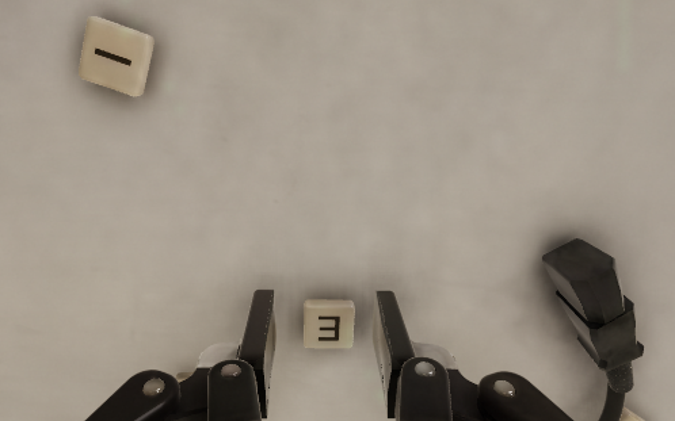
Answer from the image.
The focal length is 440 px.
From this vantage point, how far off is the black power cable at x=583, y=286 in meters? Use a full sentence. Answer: The black power cable at x=583, y=286 appears at a camera distance of 0.147 meters.
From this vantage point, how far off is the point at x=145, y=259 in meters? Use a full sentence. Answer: The point at x=145, y=259 appears at a camera distance of 0.161 meters.
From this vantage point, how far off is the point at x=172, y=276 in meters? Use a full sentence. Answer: The point at x=172, y=276 appears at a camera distance of 0.164 meters.
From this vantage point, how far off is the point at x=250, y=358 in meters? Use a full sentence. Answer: The point at x=250, y=358 appears at a camera distance of 0.121 meters.
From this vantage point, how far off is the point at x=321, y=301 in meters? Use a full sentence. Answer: The point at x=321, y=301 appears at a camera distance of 0.169 meters.
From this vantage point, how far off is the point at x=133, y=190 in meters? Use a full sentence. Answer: The point at x=133, y=190 appears at a camera distance of 0.151 meters.
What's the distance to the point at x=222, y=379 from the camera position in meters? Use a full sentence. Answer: The camera is separated from the point at x=222, y=379 by 0.109 meters.
